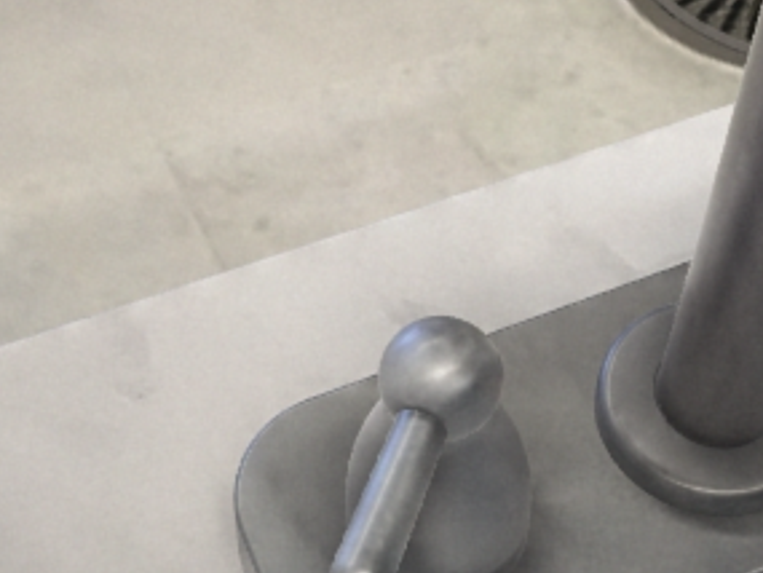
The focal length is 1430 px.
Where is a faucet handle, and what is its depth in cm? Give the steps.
Position in the image: (443, 534)
Opposite edges: (350, 452), (529, 483)
Apparent size = √((529 − 350)² + (483 − 452)²) = 182 px
Actual size ≈ 2.6 cm
Depth = focal length × actual size ÷ apparent size = 1430 × 2.6 ÷ 182 = 20.4 cm
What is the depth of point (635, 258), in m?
0.274
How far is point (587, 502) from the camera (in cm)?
22.6
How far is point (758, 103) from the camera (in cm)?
16.7
